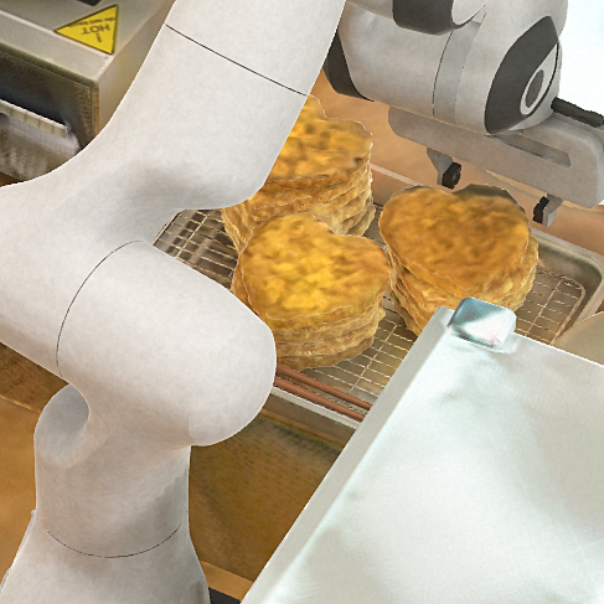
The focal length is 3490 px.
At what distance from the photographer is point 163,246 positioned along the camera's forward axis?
3.085m

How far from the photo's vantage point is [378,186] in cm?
310.8

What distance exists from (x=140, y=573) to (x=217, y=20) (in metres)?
0.428

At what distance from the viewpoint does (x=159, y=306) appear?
7.616 ft

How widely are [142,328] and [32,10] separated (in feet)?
2.499

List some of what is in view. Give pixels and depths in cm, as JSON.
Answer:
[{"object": "heart cake", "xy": [495, 233], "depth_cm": 298.1}]

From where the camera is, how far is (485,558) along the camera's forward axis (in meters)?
2.255

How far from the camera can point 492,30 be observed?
2.768 metres

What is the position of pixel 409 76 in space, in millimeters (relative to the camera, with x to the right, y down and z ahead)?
(86, -180, 2779)

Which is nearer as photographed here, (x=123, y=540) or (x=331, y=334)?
(x=123, y=540)

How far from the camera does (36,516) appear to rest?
2.522 m

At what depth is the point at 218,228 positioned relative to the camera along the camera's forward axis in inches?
122.14

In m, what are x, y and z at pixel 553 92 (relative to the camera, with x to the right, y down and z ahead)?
(0.209, -0.174, 2.902)

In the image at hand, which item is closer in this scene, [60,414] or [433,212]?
[60,414]

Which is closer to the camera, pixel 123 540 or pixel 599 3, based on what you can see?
pixel 123 540

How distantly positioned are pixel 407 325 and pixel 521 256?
4.52 inches

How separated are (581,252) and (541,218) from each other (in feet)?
0.236

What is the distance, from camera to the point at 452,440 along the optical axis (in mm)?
2327
